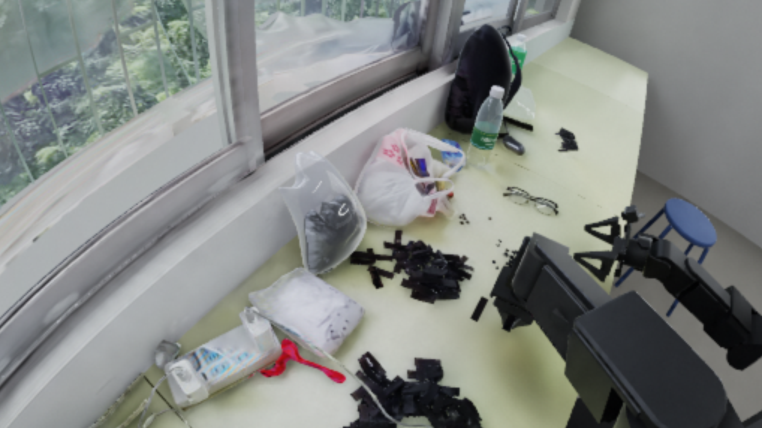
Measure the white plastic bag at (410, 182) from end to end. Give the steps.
Physical size ≈ 18.8 cm
Opposite edges: (363, 167), (447, 194)
Size in pixels = √((447 - 363)² + (194 - 167)²) = 88 px
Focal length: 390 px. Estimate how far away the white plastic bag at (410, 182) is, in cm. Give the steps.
Depth = focal length × physical size / size in pixels = 390 × 18.8 / 88 = 83.3 cm
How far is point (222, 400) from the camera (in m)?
0.522
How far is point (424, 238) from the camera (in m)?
0.818
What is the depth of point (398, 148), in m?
0.848
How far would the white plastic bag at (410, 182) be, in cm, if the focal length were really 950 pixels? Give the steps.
Depth = focal length × physical size / size in pixels = 950 × 18.8 / 88 = 203.0 cm
